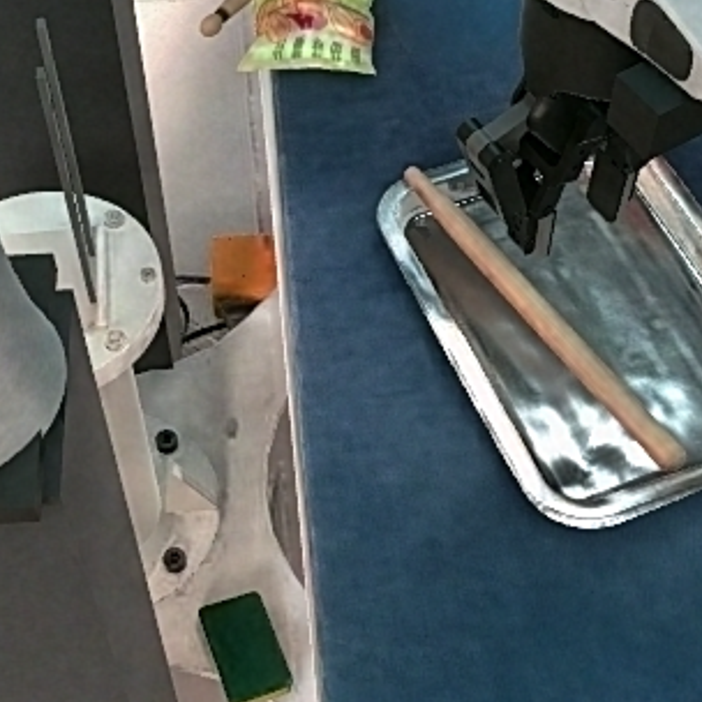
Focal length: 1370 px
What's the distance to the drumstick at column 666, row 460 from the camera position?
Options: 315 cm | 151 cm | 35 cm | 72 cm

72 cm

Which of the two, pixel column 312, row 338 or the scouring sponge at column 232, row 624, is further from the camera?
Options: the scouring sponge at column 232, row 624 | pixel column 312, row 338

the scouring sponge at column 232, row 624

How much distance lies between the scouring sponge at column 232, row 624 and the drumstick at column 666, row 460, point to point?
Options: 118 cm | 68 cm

68 cm

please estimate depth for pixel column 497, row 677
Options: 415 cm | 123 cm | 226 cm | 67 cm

67 cm

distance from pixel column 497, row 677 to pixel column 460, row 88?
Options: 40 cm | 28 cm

40 cm

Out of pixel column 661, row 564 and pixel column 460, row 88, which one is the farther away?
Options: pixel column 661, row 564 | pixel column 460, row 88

pixel column 460, row 88

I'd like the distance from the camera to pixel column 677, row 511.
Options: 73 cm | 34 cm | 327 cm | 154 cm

73 cm

